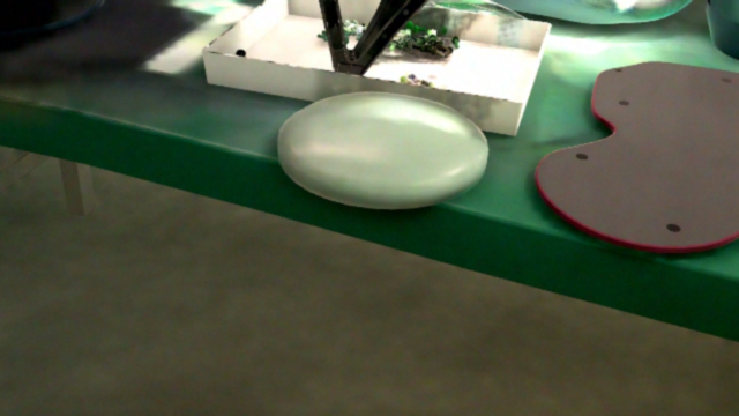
Question: dist the screws located at [435, 45] to the surface at [477, 35]? Report lengths in centimetres. No need to be exact. Answer in JSON.
Answer: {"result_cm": 3}

Question: Which one is deeper in the image, the pale rounded disc located at [390, 157] or the surface at [570, 124]? Answer in JSON.
Answer: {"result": "surface at [570, 124]"}

Question: Estimate the distance between the camera and the screws located at [435, 45]. Report lengths in centimetres. No need to be exact. Answer in JSON.
Answer: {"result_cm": 47}

Question: camera to the surface at [634, 87] distance pls
Report lengths in centimetres. No need to be exact. Answer in JSON.
Answer: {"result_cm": 44}

Question: farther from camera: the surface at [544, 12] than the surface at [131, 170]? Answer in JSON.
Answer: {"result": true}

Question: Depth of the surface at [86, 36] from the viewer? Report lengths in centimetres. No need to be exact. Answer in JSON.
Answer: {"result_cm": 48}

